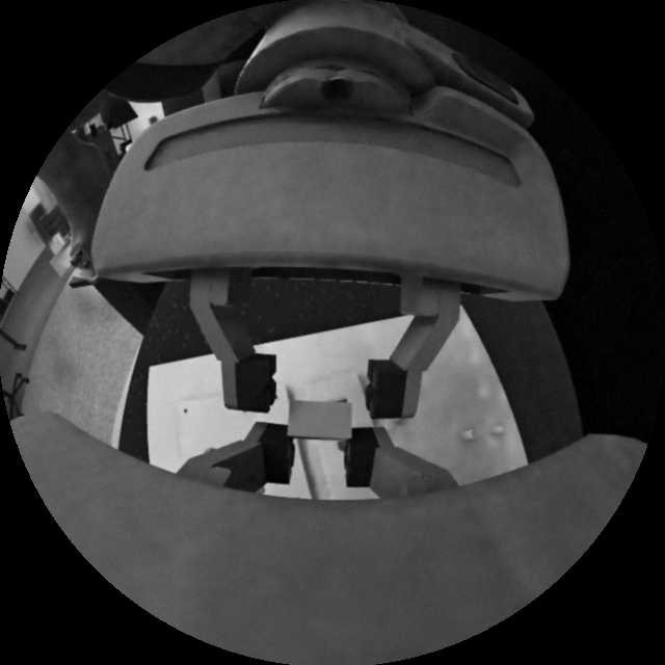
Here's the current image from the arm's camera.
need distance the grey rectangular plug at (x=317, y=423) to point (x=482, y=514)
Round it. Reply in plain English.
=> About 6 centimeters apart.
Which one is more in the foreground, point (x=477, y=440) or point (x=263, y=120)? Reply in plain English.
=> Point (x=263, y=120).
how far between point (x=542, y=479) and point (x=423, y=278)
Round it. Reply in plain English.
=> Somewhere around 6 centimeters.
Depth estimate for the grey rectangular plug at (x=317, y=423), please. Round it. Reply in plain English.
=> It's about 7 centimeters away.
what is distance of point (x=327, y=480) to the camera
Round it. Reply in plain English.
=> Roughly 16 centimeters.
